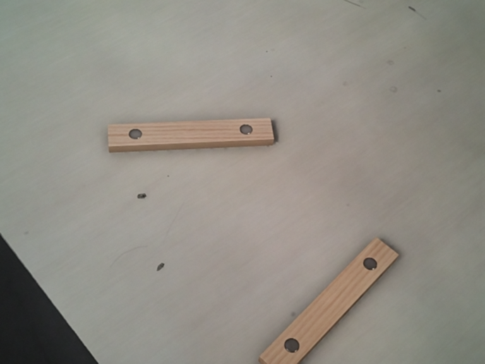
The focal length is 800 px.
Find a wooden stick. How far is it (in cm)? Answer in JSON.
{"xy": [180, 138], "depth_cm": 50.9}
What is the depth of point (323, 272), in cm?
47.1
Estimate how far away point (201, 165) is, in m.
0.507
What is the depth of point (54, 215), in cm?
47.8
